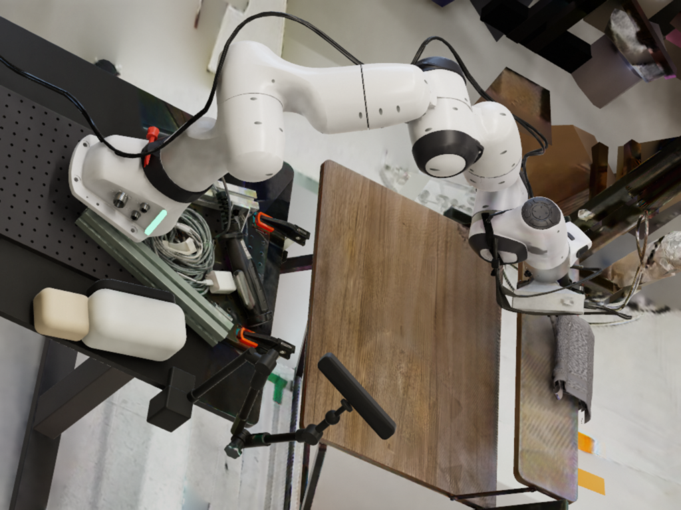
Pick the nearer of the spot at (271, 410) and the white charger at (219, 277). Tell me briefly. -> Should be the white charger at (219, 277).
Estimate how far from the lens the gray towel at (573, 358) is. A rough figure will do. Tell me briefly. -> About 4.7 metres from the camera.
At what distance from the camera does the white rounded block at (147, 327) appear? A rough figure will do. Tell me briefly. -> Close to 4.1 metres.
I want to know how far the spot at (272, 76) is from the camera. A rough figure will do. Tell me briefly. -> 4.0 metres from the camera.
